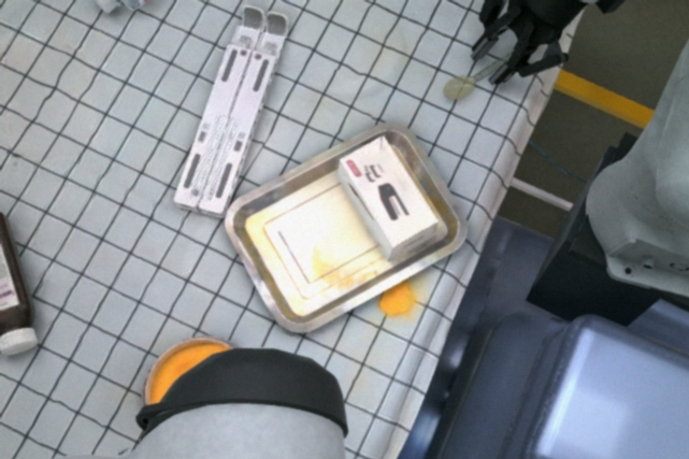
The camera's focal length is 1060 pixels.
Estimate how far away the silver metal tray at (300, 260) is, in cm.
127.6
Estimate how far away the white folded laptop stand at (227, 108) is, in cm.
130.0
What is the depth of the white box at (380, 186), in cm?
124.8
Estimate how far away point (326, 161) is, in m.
1.291
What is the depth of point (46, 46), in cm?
133.6
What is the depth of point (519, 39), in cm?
126.9
